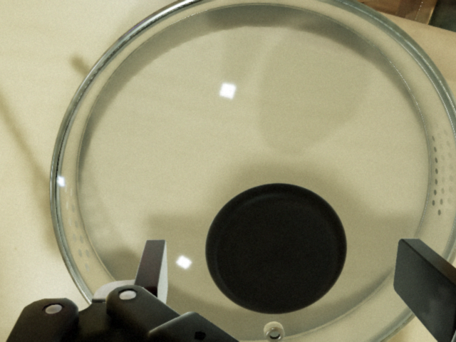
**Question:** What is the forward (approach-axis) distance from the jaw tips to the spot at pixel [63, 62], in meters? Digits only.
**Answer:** 0.070

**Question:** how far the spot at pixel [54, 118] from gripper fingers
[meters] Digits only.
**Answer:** 0.137

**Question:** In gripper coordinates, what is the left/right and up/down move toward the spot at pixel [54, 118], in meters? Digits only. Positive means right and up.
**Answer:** (-0.110, 0.043)

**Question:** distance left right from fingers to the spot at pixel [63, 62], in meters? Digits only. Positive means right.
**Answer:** -0.103

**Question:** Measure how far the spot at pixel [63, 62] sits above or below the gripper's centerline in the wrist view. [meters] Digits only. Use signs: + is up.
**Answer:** 0.073

